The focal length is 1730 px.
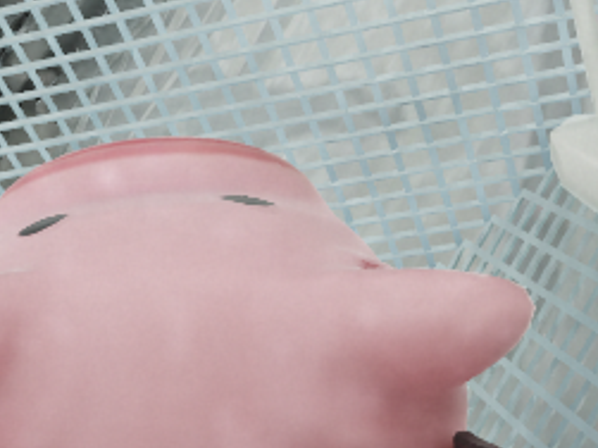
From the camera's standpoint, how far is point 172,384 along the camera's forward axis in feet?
0.28

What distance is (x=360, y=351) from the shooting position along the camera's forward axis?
0.282 feet

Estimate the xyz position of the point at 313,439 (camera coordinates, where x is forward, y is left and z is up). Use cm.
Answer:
(8.5, -0.1, -1.1)

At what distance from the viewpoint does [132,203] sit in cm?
9.4

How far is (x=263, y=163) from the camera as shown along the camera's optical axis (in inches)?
3.99

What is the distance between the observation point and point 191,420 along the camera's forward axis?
0.279 ft

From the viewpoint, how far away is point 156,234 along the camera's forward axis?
3.53 inches

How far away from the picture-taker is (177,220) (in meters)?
0.09

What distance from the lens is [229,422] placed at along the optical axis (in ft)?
0.28

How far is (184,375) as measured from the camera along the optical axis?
0.282 feet
